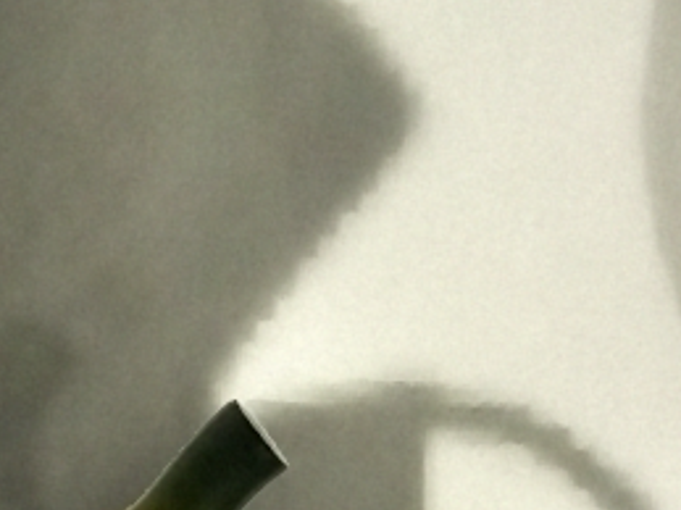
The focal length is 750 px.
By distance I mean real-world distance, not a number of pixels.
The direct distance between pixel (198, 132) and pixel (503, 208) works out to 5.1 centimeters.
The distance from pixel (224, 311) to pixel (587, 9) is 7.9 centimeters.
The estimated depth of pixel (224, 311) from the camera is 12.1 centimeters.
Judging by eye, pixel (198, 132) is 12.2 centimeters from the camera.
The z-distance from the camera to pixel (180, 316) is 11.9 centimeters.
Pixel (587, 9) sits 14.6 centimeters from the camera.
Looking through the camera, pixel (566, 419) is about 13.9 centimeters away.
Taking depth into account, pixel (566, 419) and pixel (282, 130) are 6.6 centimeters apart.
